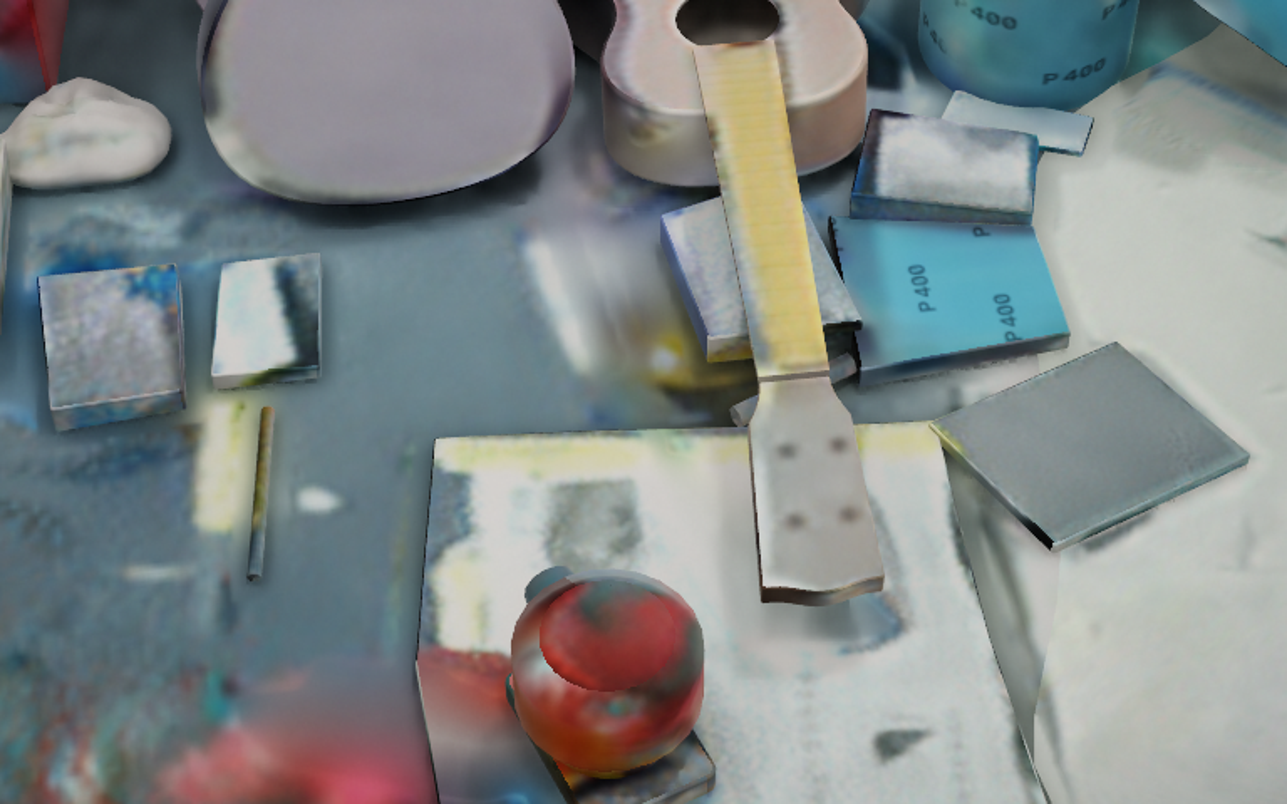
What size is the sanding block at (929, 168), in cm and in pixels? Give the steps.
Actual size: about 10.7 cm
Endpoints: (858, 163), (1035, 177)
Apparent size = sqrt((1035 - 858)^2 + (177 - 163)^2) = 178 px
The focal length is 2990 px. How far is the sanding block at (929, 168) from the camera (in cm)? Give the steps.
Depth = focal length * actual size / apparent size = 2990 * 10.7 / 178 = 179.7 cm
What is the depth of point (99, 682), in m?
1.57
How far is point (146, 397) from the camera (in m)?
1.68
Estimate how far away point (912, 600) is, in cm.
159.8
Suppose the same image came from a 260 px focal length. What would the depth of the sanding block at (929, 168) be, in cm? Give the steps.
Depth = focal length * actual size / apparent size = 260 * 10.7 / 178 = 15.6 cm
